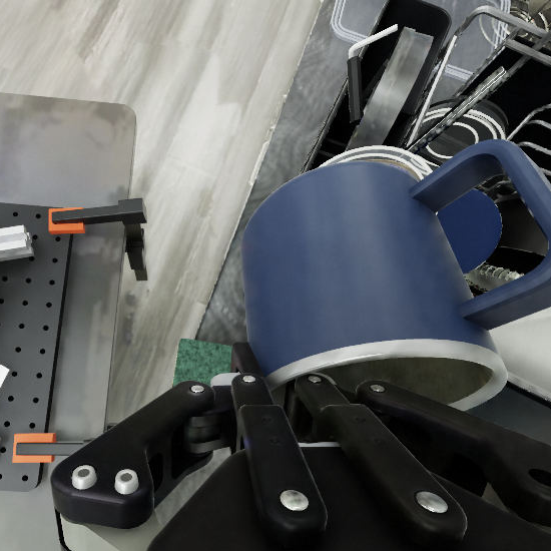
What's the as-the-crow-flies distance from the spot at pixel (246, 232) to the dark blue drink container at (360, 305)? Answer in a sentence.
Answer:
The estimated distance from the dark blue drink container at (360, 305) to the spot at pixel (246, 232) is 7.7 centimetres.
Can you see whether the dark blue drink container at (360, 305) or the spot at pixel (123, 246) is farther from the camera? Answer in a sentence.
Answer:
Comparing how far the dark blue drink container at (360, 305) and the spot at pixel (123, 246) are from the camera, the farther is the spot at pixel (123, 246).
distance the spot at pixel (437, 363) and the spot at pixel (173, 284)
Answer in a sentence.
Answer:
The actual distance between the spot at pixel (437, 363) and the spot at pixel (173, 284) is close to 110.9 centimetres.
